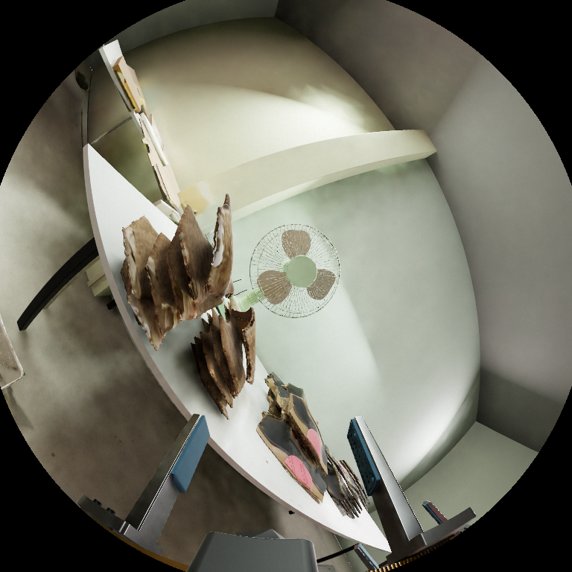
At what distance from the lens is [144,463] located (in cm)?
55.8

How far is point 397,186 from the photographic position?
1456mm

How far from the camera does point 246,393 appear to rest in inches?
21.05

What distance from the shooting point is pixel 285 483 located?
0.312m

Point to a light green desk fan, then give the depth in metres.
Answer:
(305, 269), 0.882 metres

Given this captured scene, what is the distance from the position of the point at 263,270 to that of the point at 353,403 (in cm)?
122.2

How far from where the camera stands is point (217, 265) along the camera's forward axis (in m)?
0.210

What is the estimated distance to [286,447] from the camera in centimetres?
44.1

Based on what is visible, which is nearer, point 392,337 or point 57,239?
point 57,239

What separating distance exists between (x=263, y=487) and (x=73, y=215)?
1.674 metres

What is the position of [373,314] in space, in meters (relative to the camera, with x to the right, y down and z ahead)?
(0.633, 0.208, 1.412)

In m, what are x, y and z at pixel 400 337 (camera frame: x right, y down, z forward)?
(0.920, 0.411, 1.474)

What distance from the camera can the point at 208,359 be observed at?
0.288 metres

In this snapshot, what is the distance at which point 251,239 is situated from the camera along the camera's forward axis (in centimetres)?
123.0

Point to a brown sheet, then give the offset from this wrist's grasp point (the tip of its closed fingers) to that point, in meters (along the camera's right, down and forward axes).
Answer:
(223, 259), offset (-0.062, -0.123, 0.104)

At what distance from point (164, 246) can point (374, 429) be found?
2.064 metres

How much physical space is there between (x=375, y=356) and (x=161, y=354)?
153.1cm

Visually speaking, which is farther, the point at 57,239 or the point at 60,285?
the point at 57,239
